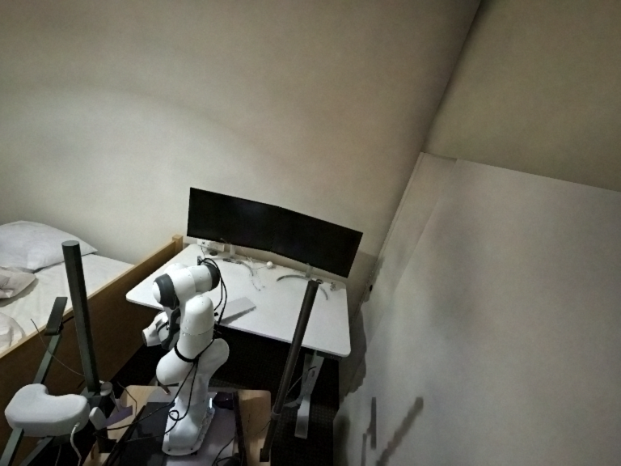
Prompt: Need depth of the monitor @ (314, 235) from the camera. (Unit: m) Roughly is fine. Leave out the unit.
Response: 1.7

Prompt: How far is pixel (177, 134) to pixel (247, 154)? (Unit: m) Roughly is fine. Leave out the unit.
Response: 0.5

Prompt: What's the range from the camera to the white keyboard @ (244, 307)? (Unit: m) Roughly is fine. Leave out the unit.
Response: 1.5

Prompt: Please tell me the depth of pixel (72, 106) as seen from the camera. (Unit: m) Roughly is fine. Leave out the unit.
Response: 1.7

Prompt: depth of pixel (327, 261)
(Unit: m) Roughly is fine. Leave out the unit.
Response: 1.7

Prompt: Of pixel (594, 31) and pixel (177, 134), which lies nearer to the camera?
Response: pixel (594, 31)

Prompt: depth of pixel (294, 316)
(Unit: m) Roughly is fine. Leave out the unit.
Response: 1.5

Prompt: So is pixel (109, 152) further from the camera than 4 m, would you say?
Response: No

